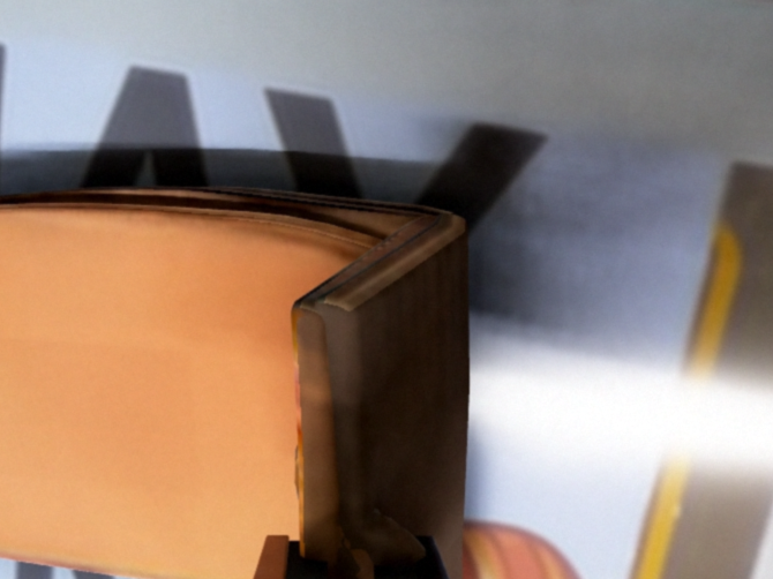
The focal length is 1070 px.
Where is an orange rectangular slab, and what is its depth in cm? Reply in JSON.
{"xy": [249, 344], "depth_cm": 25.1}
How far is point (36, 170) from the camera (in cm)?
29.0
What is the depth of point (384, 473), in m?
0.20
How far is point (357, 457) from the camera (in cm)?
19.3
